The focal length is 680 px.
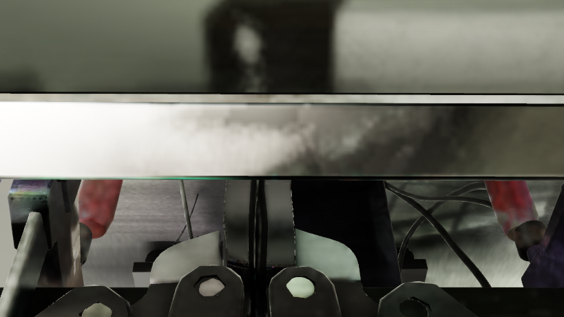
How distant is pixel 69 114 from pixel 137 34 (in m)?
0.02

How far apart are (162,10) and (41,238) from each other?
153mm

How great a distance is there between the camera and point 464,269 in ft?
5.04

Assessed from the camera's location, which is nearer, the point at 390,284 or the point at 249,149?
the point at 249,149

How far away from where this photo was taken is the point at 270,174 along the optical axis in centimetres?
11.7

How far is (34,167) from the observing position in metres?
0.12

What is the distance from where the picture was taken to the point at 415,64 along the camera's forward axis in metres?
0.11

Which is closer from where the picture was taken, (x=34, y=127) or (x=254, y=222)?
(x=34, y=127)

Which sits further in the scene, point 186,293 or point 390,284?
point 390,284

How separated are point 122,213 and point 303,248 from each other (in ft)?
4.29

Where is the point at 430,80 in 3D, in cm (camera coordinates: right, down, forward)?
(2.4, -1.3, 11.0)

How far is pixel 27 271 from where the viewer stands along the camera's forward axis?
0.23 meters

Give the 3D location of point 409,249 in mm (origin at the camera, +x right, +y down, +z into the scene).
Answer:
(277, 197, 1485)

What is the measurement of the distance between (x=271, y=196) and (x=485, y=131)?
4.9cm

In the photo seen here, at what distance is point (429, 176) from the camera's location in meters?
0.12

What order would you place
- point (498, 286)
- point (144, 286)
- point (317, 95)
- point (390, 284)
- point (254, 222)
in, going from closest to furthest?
point (317, 95), point (254, 222), point (390, 284), point (144, 286), point (498, 286)

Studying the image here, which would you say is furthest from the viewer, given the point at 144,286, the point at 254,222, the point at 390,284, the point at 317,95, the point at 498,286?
the point at 498,286

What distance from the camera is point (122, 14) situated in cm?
12.3

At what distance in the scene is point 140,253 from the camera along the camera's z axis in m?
1.48

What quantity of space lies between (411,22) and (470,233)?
139.3 centimetres

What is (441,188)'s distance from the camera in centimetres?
135.7

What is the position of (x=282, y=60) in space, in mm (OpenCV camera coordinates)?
(0, -16, 113)
